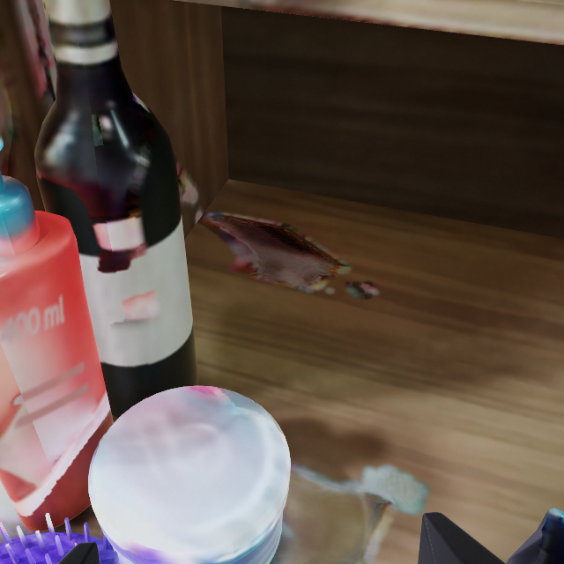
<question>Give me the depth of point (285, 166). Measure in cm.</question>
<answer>Looks like 60.2 cm.</answer>
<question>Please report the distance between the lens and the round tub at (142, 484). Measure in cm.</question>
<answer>About 29.9 cm.</answer>
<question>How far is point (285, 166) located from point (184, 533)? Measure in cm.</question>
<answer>Around 39.3 cm.</answer>
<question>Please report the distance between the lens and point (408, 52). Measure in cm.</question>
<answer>It's 50.2 cm away.</answer>
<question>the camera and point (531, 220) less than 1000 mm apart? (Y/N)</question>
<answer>Y</answer>
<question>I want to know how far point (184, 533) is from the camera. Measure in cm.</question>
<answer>The camera is 28.1 cm from point (184, 533).</answer>
